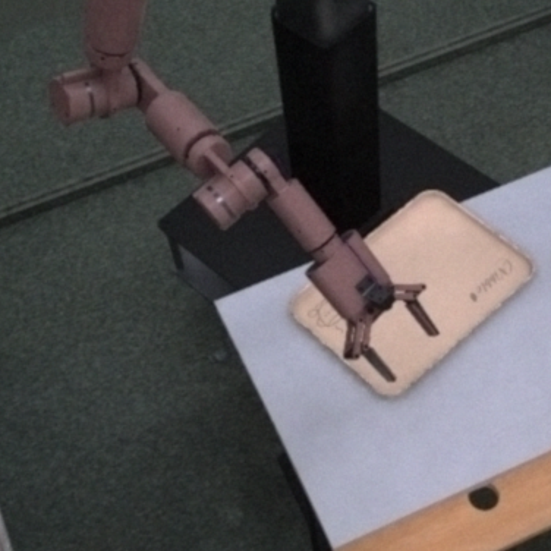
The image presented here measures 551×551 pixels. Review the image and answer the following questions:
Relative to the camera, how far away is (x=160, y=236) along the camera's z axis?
2844mm

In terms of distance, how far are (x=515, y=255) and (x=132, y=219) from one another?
1.22 meters

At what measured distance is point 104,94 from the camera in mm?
1498

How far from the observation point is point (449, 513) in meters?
1.73

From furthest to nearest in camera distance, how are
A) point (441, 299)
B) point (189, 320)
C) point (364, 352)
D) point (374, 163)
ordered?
point (189, 320)
point (374, 163)
point (441, 299)
point (364, 352)

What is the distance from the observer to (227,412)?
2.54 m

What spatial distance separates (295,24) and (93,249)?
1.11 meters

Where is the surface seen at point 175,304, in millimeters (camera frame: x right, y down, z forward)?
(-244, 69, 2723)

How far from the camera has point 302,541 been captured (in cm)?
235.4

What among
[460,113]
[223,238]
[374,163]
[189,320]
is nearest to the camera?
[374,163]

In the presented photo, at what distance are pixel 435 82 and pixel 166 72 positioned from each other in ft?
2.49

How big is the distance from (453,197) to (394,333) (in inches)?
23.78

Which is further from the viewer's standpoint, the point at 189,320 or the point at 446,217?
the point at 189,320

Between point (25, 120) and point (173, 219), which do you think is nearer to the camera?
point (173, 219)

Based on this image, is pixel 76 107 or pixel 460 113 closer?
pixel 76 107

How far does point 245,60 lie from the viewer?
316.8 cm

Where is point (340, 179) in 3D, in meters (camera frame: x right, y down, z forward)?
(0.128, -0.188, 2.182)

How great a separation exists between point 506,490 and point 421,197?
575mm

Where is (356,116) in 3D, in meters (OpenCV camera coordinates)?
(0.152, -0.298, 2.089)

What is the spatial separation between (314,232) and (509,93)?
5.714ft

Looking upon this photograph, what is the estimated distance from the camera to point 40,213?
9.577 feet

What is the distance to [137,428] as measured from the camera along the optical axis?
254.2 cm

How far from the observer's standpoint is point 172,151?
57.83 inches
